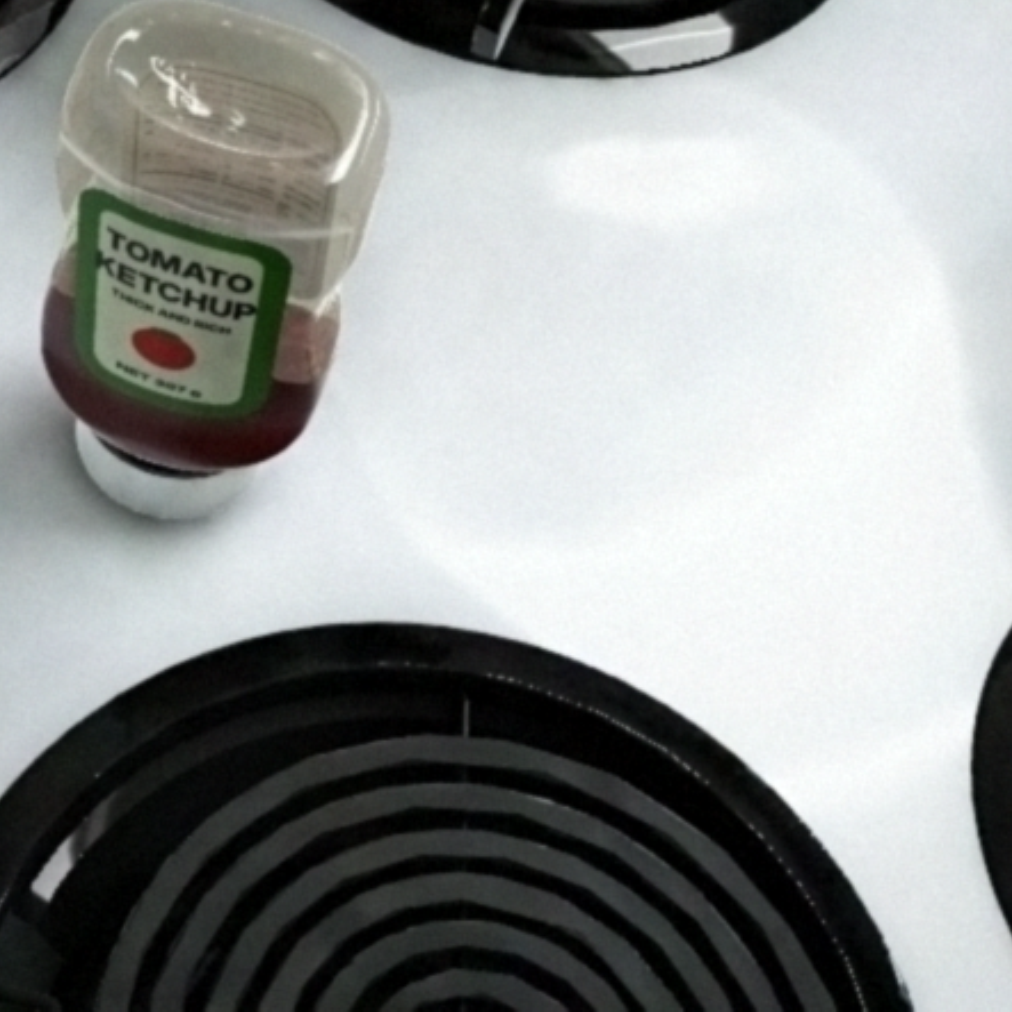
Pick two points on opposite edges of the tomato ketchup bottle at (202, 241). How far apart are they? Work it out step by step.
True span ≈ 6.8 cm
Edges: (59, 202), (342, 279)
Apparent span = √((342 − 59)² + (279 − 202)²) = 293 px
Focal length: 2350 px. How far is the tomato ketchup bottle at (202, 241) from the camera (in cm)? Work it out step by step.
Depth = focal length × true span ÷ apparent span = 2350 × 6.8 ÷ 293 = 54.5 cm
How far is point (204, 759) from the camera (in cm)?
59.5
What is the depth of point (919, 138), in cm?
74.0
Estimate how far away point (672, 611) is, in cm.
63.1
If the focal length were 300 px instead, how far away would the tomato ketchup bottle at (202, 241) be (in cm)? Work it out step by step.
Depth = focal length × true span ÷ apparent span = 300 × 6.8 ÷ 293 = 7.0 cm
